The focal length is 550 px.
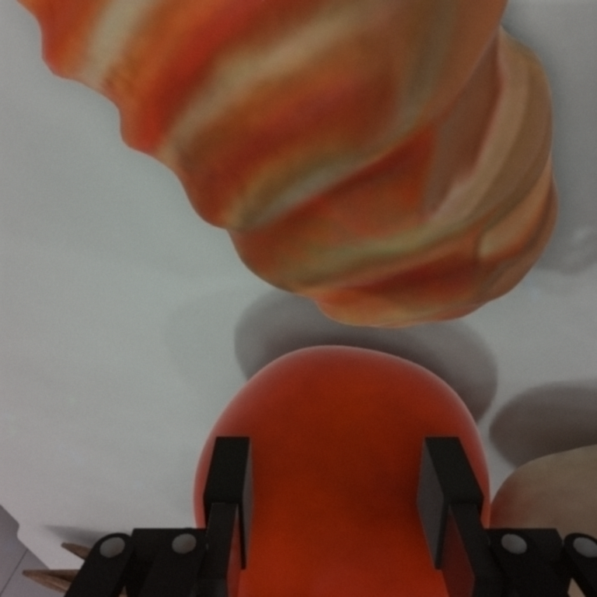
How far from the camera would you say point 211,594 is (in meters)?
0.08

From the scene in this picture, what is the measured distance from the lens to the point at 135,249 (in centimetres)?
15.4

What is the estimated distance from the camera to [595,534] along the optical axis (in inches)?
4.83

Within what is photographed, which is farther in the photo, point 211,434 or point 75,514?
point 75,514

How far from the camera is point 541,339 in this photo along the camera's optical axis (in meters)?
0.14

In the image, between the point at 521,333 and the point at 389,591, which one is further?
the point at 521,333

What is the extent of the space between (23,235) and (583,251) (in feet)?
0.49

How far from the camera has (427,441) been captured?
10.4cm

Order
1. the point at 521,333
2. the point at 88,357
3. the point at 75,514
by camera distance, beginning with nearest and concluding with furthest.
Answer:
the point at 521,333, the point at 88,357, the point at 75,514

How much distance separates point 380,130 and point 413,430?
0.07 m

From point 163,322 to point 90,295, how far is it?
2.5cm

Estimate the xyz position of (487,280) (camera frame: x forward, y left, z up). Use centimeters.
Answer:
(8.9, -3.1, 0.3)

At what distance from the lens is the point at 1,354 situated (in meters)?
0.23

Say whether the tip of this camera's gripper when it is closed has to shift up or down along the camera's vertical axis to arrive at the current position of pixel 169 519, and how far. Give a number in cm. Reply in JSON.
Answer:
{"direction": "down", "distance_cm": 9.6}

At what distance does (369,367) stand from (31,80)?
102mm

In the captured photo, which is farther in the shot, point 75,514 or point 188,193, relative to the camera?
point 75,514

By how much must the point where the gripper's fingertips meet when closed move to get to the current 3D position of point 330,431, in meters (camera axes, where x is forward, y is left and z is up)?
(0.012, 0.000, 0.005)

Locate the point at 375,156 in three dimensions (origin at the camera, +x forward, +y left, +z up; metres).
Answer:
(0.073, -0.010, 0.019)

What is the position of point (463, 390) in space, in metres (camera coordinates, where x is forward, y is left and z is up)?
(0.158, -0.048, -0.027)

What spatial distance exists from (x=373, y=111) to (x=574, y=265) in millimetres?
70

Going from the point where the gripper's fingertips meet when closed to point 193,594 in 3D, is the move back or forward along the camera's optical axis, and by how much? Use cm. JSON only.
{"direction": "back", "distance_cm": 3.4}

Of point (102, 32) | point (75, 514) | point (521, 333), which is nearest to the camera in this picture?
point (102, 32)

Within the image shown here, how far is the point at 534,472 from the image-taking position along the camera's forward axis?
0.14 metres

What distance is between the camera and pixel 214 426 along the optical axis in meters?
0.15

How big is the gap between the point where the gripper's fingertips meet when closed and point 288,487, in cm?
1.4

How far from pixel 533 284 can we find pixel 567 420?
0.05 meters

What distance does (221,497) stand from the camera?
0.300 ft
